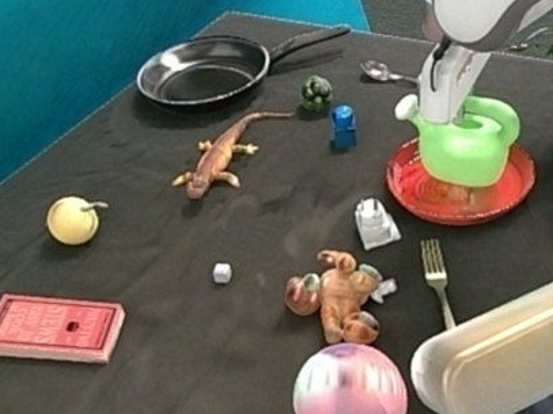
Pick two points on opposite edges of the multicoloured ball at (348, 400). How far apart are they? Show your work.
True size ≈ 10.7 cm
Edges: (293, 400), (405, 400)
Size in the image = 405 - 293 = 112 px
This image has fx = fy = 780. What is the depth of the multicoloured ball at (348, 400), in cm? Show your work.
Depth = focal length · true size / size in the image = 780 · 10.7 / 112 = 74.5 cm
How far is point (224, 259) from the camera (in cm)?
102.4
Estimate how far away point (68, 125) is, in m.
1.348
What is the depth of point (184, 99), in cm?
134.9
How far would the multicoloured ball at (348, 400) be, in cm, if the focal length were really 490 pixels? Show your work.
Depth = focal length · true size / size in the image = 490 · 10.7 / 112 = 46.8 cm
